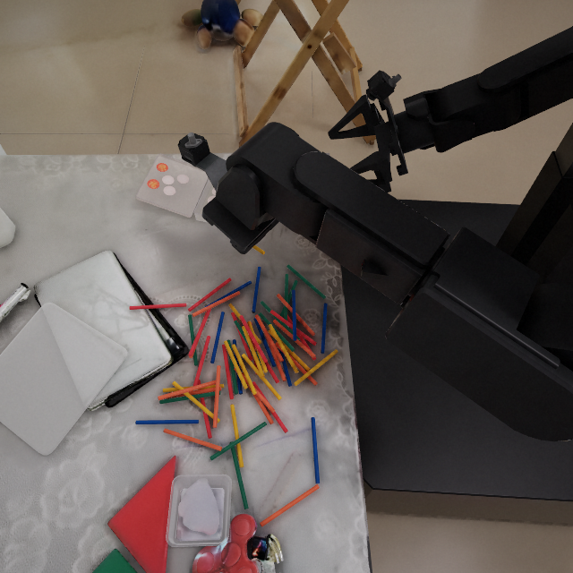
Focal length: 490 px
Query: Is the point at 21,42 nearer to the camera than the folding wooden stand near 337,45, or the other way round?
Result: folding wooden stand near 337,45
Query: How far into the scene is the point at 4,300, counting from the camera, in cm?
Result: 68
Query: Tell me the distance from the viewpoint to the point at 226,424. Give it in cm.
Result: 59
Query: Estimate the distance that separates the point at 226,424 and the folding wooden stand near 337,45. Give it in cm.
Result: 108
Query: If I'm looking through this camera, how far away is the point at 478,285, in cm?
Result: 39
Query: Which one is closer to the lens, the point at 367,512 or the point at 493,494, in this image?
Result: point at 493,494
